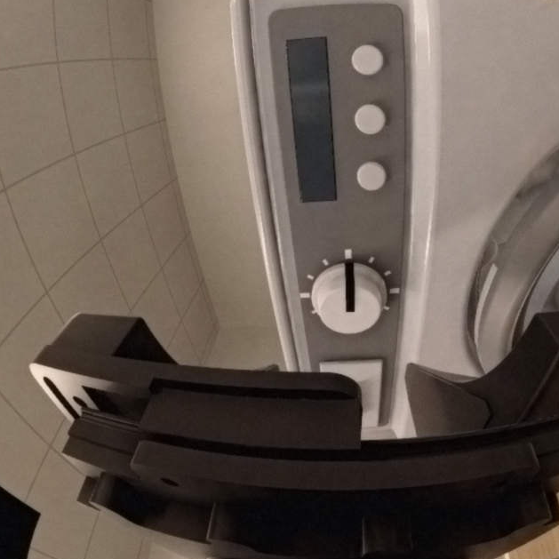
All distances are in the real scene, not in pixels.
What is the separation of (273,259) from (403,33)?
0.152 metres

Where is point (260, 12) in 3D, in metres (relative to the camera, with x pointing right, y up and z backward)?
(-0.016, 0.134, -0.131)

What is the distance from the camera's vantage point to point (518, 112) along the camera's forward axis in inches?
4.76

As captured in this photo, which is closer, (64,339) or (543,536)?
(64,339)

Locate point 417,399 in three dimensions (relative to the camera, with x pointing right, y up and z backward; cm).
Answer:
(5.7, -5.3, -12.8)

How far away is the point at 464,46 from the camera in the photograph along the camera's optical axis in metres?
0.110

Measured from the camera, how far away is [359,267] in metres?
0.197

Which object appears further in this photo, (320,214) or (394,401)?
(394,401)

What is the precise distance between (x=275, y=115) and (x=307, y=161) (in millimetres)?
31

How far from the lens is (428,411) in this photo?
110mm

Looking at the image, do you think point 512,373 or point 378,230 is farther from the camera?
point 378,230

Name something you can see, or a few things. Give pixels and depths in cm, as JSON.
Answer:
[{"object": "washing machine dial", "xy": [341, 299], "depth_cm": 19.6}]

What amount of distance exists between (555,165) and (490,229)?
0.182 meters

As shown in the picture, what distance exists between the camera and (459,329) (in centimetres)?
20.3

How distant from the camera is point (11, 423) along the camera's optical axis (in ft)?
3.954

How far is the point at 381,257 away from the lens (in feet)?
0.646

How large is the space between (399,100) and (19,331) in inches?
75.59

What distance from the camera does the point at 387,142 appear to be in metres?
0.158
